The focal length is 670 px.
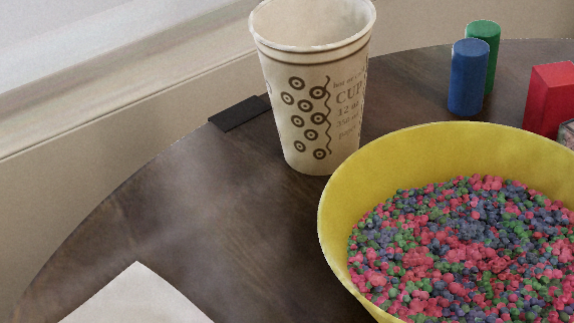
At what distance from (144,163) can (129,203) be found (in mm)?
506

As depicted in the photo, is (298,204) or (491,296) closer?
(491,296)

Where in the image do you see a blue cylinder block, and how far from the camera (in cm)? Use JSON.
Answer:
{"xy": [469, 85], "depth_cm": 53.9}

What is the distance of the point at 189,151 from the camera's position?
0.558 meters

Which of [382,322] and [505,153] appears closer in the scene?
[382,322]

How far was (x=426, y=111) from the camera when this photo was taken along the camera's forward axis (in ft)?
1.870

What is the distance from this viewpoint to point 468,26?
555 mm

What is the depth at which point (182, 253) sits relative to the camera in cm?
47.2

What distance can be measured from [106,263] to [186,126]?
567mm

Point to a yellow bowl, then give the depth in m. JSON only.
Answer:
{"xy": [429, 163], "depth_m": 0.456}

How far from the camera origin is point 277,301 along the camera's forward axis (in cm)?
43.2

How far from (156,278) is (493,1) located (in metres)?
1.060

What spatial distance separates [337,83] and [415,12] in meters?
0.786

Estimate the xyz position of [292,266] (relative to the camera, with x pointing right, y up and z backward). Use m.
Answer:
(0.004, -0.071, -0.453)

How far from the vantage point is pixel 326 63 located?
44.2 centimetres

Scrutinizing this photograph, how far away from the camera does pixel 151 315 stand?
0.423m

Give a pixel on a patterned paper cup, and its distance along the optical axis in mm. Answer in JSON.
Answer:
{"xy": [320, 102], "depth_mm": 466}

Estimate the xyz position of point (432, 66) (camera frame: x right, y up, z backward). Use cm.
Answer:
(13.5, 8.8, -62.1)

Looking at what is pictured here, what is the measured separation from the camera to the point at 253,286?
0.443m

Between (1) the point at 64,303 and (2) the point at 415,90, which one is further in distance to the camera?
(2) the point at 415,90
